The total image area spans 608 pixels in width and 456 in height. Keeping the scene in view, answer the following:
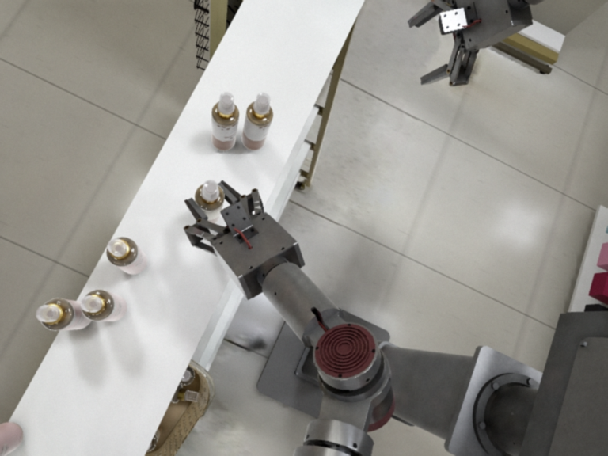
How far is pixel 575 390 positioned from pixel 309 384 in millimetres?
1434

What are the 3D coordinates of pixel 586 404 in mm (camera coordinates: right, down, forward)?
(300, 188, 519)

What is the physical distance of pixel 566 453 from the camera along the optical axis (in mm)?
514

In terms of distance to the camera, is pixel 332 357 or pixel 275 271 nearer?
pixel 332 357

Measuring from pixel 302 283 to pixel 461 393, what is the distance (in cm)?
39.2

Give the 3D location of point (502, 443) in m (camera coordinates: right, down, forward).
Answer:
(0.284, 0.309, 0.698)

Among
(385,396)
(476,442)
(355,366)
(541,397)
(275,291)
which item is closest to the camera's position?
(355,366)

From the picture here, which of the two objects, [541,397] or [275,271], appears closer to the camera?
[275,271]

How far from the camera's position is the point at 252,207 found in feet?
2.234

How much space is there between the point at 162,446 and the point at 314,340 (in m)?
0.846

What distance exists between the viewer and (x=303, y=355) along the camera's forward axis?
6.190 ft

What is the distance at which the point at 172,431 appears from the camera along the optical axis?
1.149 m

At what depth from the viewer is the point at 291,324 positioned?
497 mm

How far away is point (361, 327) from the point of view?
470 mm

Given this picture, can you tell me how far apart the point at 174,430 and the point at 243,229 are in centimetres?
74.9

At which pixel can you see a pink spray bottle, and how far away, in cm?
(112, 312), 66.3 cm

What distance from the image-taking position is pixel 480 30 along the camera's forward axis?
0.662m

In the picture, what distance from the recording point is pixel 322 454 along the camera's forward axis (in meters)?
0.403
